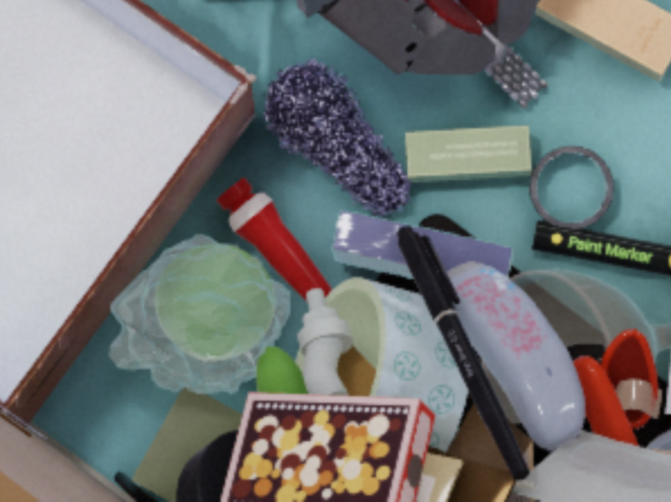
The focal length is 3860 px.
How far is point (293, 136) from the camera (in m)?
1.77
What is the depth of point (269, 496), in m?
1.67
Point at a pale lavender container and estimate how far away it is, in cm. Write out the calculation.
Location: (485, 318)
Endpoints: (466, 261), (577, 438)
Apparent size = √((577 − 466)² + (438 − 261)²) = 209 px
True size ≈ 9.4 cm
Depth = focal length × true size ÷ apparent size = 3860 × 9.4 ÷ 209 = 173.6 cm
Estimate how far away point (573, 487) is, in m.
1.66
